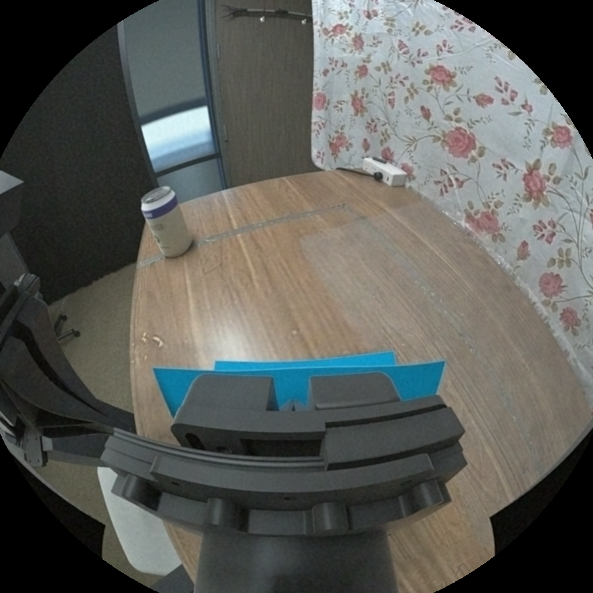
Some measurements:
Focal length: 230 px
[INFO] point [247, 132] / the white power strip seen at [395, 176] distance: 132.4 cm
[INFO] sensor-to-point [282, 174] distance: 169.4 cm
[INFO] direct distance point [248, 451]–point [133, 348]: 31.9 cm
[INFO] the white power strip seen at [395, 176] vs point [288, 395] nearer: Point [288, 395]
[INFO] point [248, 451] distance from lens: 4.1 cm
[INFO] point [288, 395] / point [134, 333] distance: 27.2 cm
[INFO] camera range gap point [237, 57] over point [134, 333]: 55.8 cm
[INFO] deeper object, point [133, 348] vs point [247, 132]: Point [247, 132]
